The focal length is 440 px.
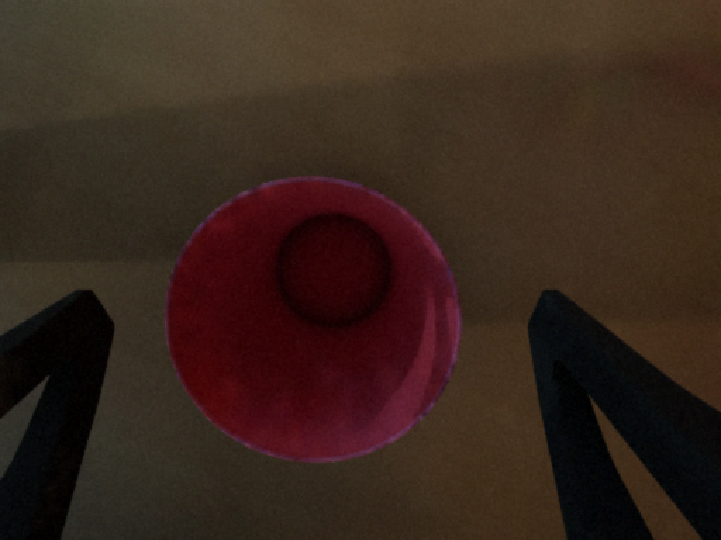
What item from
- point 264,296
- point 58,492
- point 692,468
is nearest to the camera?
point 692,468

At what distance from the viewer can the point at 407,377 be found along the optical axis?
135mm

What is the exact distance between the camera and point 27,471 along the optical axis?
3.34 inches

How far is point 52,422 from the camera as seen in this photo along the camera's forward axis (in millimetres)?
88

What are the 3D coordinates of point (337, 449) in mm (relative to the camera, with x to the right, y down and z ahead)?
(-6, 50, 123)

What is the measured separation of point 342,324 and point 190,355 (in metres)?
0.09

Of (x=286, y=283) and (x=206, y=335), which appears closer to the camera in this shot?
(x=206, y=335)

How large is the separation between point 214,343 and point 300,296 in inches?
2.55

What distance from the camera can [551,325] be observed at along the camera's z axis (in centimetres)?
9.3

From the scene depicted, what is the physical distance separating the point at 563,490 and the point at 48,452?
102mm

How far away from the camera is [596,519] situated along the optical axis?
8.2cm

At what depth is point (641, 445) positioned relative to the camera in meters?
0.07

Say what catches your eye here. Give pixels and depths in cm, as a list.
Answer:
- pink plastic cup (276,314): 18.2 cm

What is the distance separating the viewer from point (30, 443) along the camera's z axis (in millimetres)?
87

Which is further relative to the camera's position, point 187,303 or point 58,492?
point 187,303

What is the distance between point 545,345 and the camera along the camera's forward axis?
0.10 meters

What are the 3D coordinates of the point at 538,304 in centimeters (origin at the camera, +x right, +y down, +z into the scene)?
(4.0, 0.8, 9.9)
